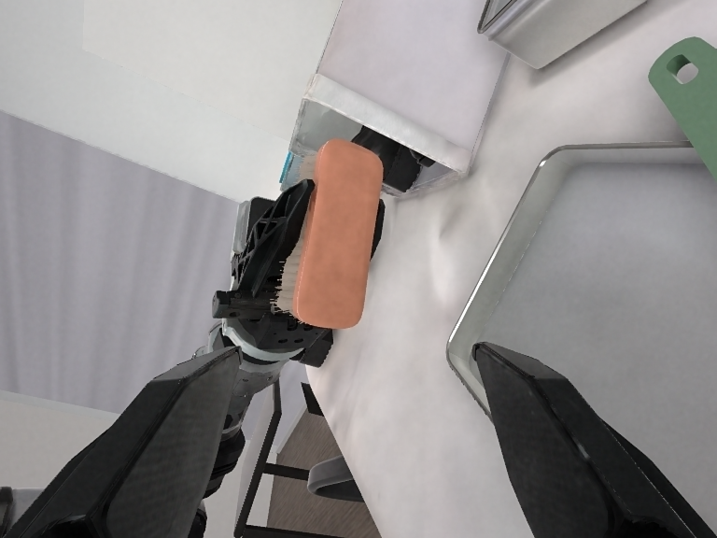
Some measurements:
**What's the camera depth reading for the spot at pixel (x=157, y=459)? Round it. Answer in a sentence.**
The distance from the camera to the spot at pixel (x=157, y=459) comes out to 6 cm.

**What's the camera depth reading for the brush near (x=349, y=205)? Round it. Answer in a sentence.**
The distance from the camera to the brush near (x=349, y=205) comes out to 16 cm.

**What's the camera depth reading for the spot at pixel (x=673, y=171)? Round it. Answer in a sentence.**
The distance from the camera to the spot at pixel (x=673, y=171) comes out to 17 cm.

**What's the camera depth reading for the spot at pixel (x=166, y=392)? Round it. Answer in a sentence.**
The distance from the camera to the spot at pixel (x=166, y=392) comes out to 6 cm.

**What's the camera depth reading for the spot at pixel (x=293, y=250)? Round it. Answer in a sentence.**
The distance from the camera to the spot at pixel (x=293, y=250) comes out to 17 cm.

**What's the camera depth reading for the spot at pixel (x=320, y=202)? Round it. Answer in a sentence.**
The distance from the camera to the spot at pixel (x=320, y=202) comes out to 16 cm.

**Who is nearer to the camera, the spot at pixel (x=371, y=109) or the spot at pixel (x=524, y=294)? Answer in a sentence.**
Measured from the camera, the closer of the spot at pixel (x=371, y=109) and the spot at pixel (x=524, y=294) is the spot at pixel (x=524, y=294).

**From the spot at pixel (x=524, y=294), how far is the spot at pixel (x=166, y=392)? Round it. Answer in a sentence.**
In the real scene, the spot at pixel (x=524, y=294) and the spot at pixel (x=166, y=392) are separated by 22 cm, point to point.

